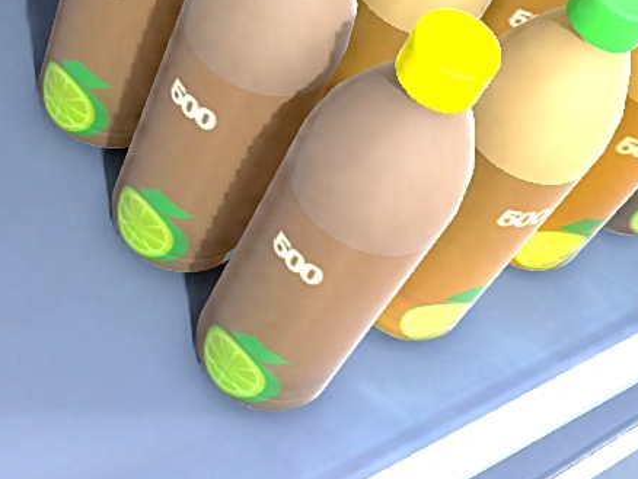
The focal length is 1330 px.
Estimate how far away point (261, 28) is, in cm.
47.0
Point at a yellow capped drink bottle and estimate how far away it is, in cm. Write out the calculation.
Position in the image: (373, 220)
Edge pixels: (278, 167), (429, 248)
Size in pixels = sqrt((429 - 278)^2 + (248 - 167)^2) = 171 px
Physical size ≈ 6.2 cm
Distance = focal length * physical size / size in pixels = 1330 * 6.2 / 171 = 48.2 cm
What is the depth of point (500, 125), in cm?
49.7
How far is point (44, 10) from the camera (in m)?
0.66
